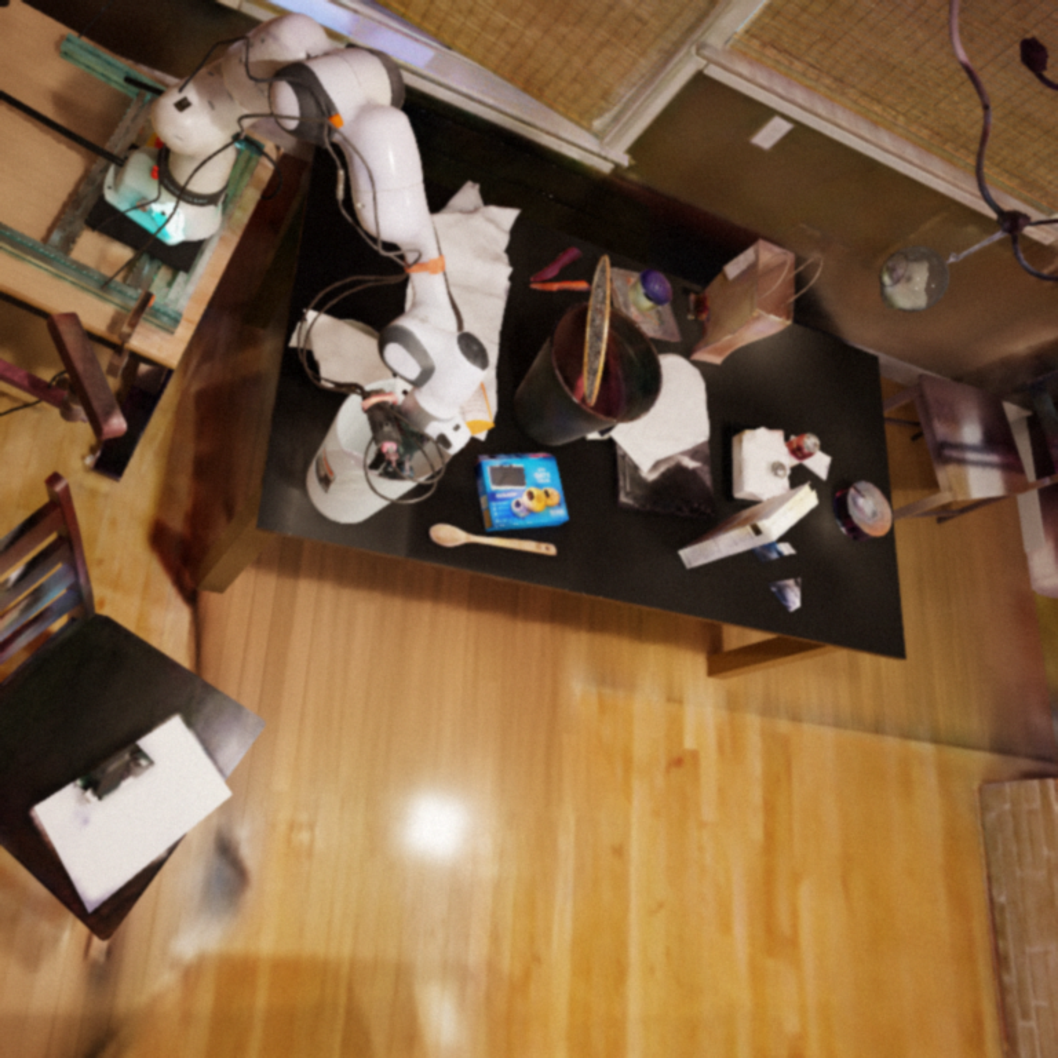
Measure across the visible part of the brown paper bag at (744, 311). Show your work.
Real size ≈ 33.0 cm
Edges: (715, 363), (780, 248)
Apparent size = √((780 - 715)² + (363 - 248)²) = 132 px
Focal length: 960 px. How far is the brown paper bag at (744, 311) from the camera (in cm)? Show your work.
Depth = focal length × real size / apparent size = 960 × 33.0 / 132 = 240.0 cm
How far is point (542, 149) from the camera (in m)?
2.981
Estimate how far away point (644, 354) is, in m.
2.133
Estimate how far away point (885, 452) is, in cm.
281.6
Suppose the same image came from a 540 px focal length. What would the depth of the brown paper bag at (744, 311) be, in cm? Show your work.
Depth = focal length × real size / apparent size = 540 × 33.0 / 132 = 135.0 cm
